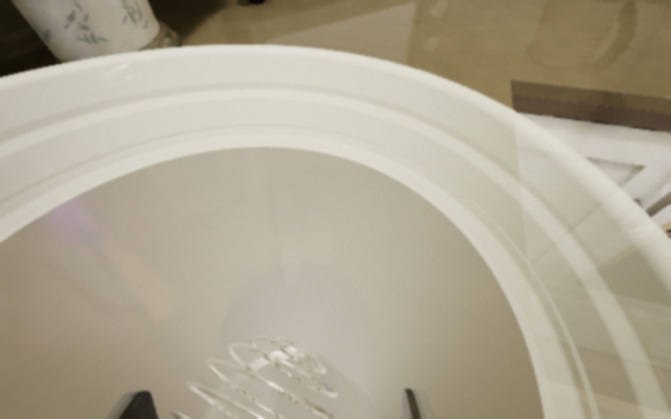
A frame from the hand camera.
* **shallower of the spot at pixel [181, 41] and the spot at pixel [159, 1]:** The spot at pixel [181, 41].
* **the spot at pixel [503, 28] distance from lens:** 43.5 centimetres.
* **larger camera distance the spot at pixel [20, 3] or the spot at pixel [155, 413]:** The spot at pixel [20, 3].
* **3D dist the spot at pixel [503, 28] to the spot at pixel [181, 41]:** 46.1 centimetres.
* **point-to-point distance the spot at pixel [159, 1]–the spot at pixel [661, 218]:** 91.9 centimetres.
